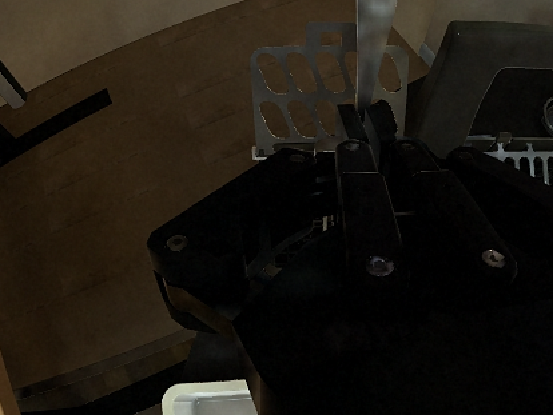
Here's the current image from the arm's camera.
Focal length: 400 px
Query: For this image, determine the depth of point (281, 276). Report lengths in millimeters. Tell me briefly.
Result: Relative to the camera, point (281, 276) sits at a depth of 86 mm.
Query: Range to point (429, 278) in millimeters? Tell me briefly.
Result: The camera sees point (429, 278) at a depth of 80 mm.
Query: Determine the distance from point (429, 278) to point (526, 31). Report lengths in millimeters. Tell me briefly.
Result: From point (429, 278) to point (526, 31) it is 147 mm.
